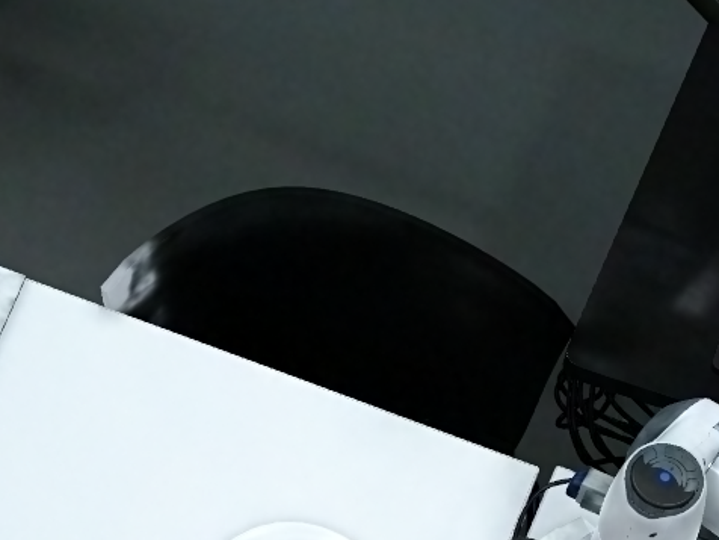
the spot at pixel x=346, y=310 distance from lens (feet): 15.1
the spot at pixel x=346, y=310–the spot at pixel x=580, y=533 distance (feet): 1.4
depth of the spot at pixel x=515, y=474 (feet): 14.3
